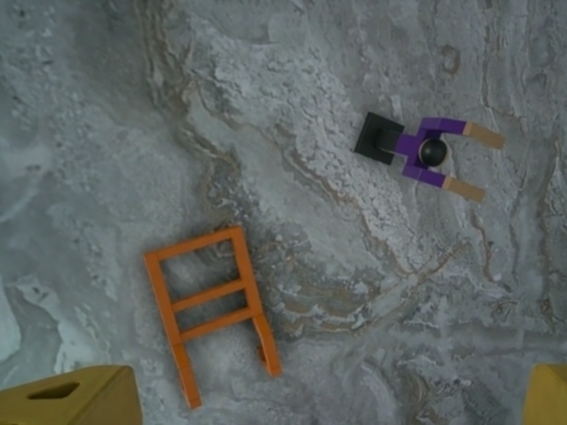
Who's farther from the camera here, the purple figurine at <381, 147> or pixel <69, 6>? The purple figurine at <381, 147>.
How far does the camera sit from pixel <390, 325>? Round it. 33 centimeters.
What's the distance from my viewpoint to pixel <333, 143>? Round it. 29 centimeters.
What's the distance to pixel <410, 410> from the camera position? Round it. 34 centimeters.
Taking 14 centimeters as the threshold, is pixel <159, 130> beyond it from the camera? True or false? True.
